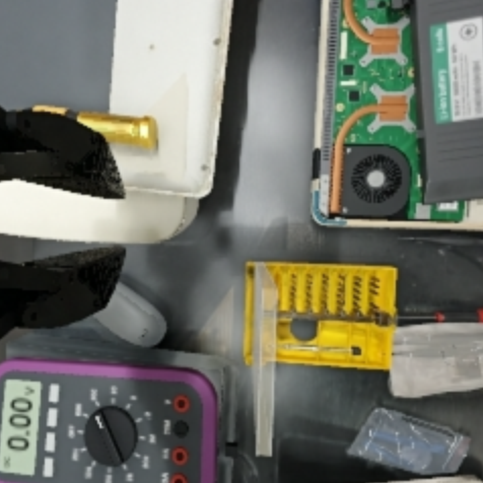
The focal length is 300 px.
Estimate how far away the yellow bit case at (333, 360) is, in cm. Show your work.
Physical size ~ 15.8 cm
Opposite edges: (245, 358), (391, 362)
Size in pixels = sqrt((391 - 245)**2 + (362 - 358)**2) = 146 px
Depth = focal length * physical size / size in pixels = 300 * 15.8 / 146 = 32.5 cm
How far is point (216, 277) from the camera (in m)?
0.354
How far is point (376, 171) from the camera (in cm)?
30.2
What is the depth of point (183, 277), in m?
0.359
